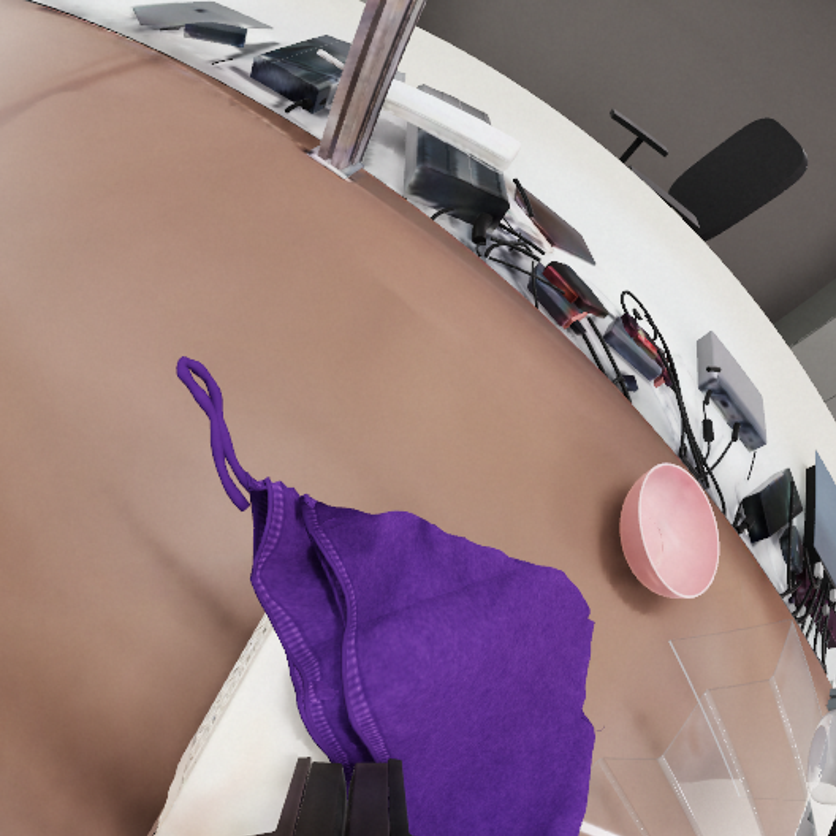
I need to point straight at the translucent bottle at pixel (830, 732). How much left/right, how much up/down, in centimetres? Leave out the unit. Positive means left and up.
=> [-38.8, -11.5]
How much further along its pointing direction must the tool tip go to reach the level of the translucent bottle, in centimetres? Leave out the unit.
=> 8.4
